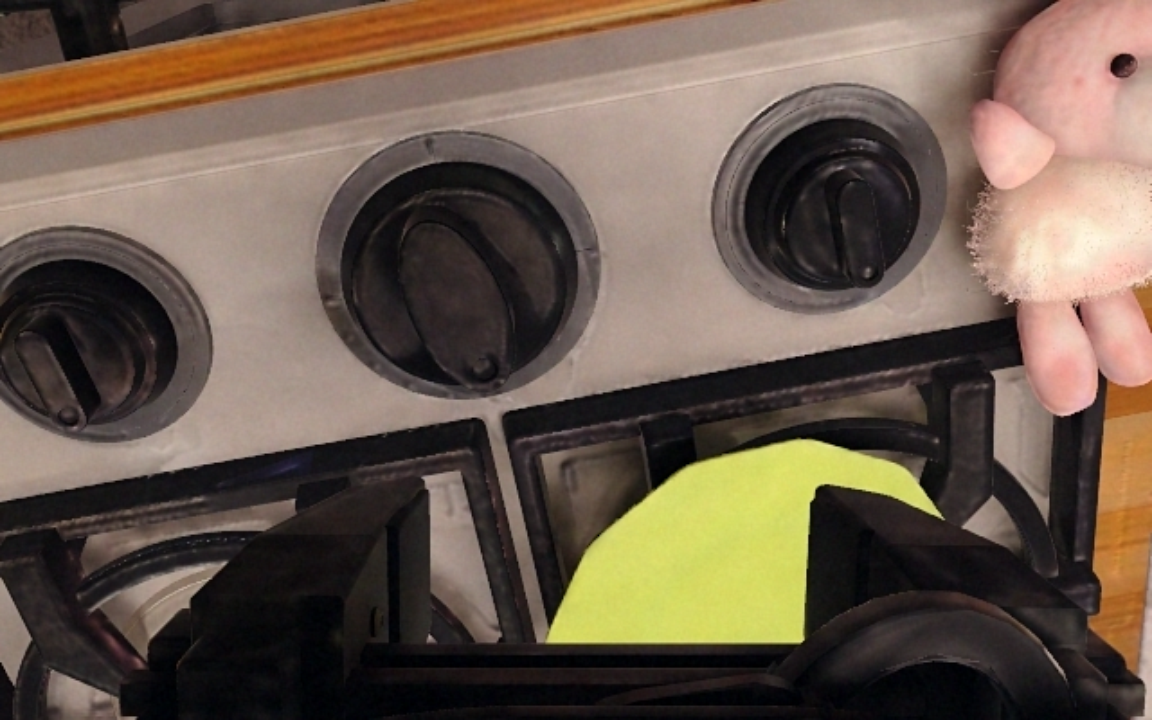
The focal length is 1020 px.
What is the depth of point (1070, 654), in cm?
9.6
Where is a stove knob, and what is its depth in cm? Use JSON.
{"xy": [101, 351], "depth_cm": 20.2}
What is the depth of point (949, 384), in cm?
21.4
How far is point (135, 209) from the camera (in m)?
0.20
